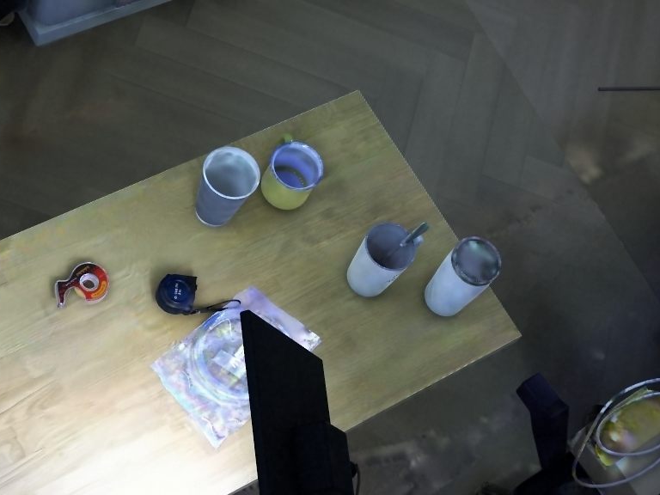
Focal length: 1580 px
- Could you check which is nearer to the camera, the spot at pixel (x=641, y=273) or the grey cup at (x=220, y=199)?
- the grey cup at (x=220, y=199)
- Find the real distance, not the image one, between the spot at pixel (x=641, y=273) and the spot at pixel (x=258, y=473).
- approx. 1.88 m
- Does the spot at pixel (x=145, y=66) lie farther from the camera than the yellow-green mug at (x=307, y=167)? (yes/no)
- yes
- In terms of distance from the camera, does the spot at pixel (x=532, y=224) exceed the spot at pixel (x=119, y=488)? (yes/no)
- yes
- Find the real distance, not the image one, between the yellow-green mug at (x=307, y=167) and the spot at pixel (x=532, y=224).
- approx. 1.07 m
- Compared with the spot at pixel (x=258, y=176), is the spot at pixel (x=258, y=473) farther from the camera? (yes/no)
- no
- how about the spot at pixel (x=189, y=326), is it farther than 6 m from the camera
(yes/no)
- no
